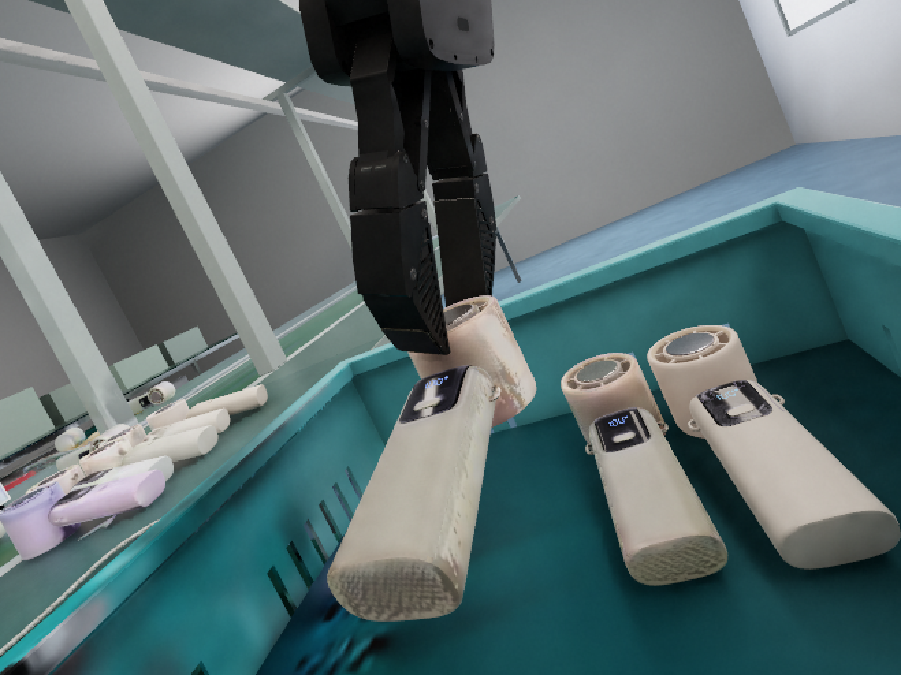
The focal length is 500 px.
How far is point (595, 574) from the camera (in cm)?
26.5
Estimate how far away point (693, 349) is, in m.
0.318
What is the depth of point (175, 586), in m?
0.290
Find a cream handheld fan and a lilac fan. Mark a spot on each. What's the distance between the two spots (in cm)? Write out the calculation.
Cream handheld fan: at (722, 402), depth ≈ 28.1 cm
Lilac fan: at (37, 517), depth ≈ 50.2 cm
Offset across the image ≈ 57.5 cm
Depth offset = 50.2 - 28.1 = 22.1 cm
Straight-line distance = √(offset across the image² + depth offset²) = √(57.5² + 22.1²) = 61.6 cm
